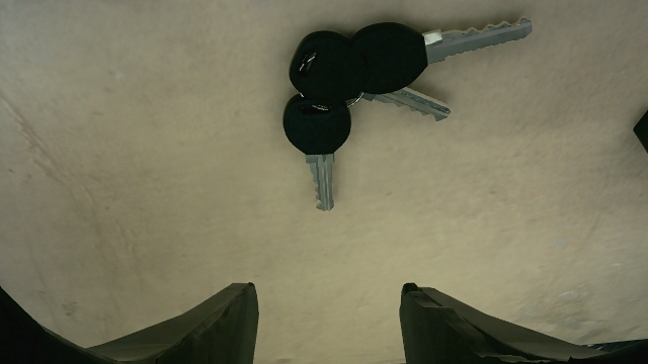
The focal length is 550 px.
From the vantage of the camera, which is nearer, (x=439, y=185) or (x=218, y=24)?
(x=218, y=24)

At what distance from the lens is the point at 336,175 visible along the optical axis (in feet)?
0.678

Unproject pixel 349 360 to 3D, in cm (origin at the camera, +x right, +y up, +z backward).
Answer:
(1.5, -10.1, -31.0)

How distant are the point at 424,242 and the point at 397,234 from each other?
0.53 inches

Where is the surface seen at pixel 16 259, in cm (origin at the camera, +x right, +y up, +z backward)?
(-13.5, -3.4, -24.0)

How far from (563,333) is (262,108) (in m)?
0.211

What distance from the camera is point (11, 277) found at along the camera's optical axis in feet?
0.819

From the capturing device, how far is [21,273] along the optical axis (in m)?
0.248

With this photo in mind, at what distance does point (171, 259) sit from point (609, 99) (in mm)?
184

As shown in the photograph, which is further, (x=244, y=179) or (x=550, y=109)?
(x=244, y=179)

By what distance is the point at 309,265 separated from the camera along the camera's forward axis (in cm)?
24.6

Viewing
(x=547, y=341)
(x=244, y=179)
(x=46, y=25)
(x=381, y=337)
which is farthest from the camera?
(x=381, y=337)

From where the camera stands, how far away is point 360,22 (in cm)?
16.2

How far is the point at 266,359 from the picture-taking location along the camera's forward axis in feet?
1.009

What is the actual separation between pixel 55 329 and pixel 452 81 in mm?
234

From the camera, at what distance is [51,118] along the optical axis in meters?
0.186

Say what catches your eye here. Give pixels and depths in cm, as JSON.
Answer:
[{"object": "black headed keys", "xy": [327, 87], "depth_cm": 17.1}]

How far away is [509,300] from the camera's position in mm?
269
